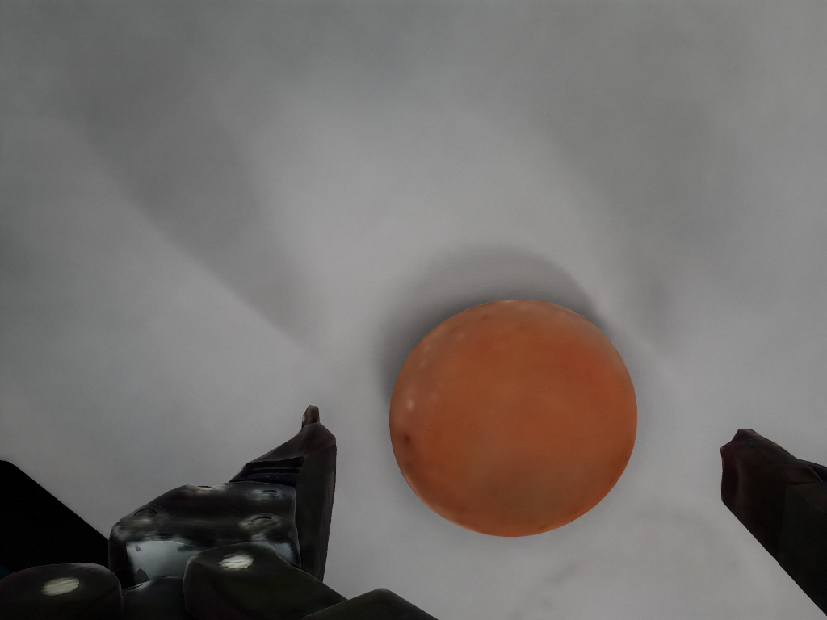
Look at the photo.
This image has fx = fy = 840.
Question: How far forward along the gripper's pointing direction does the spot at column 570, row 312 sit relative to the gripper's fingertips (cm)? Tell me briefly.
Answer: The spot at column 570, row 312: 0.5 cm.

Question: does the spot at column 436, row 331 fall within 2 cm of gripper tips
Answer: No.

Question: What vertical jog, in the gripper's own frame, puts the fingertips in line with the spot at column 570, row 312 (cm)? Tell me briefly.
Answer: It's 2.9 cm up.

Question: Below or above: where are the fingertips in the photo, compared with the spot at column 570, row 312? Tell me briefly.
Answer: In the photo, the fingertips are below the spot at column 570, row 312.

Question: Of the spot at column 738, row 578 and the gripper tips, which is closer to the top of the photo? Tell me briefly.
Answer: The gripper tips are nearer the top of the photo than the spot at column 738, row 578.

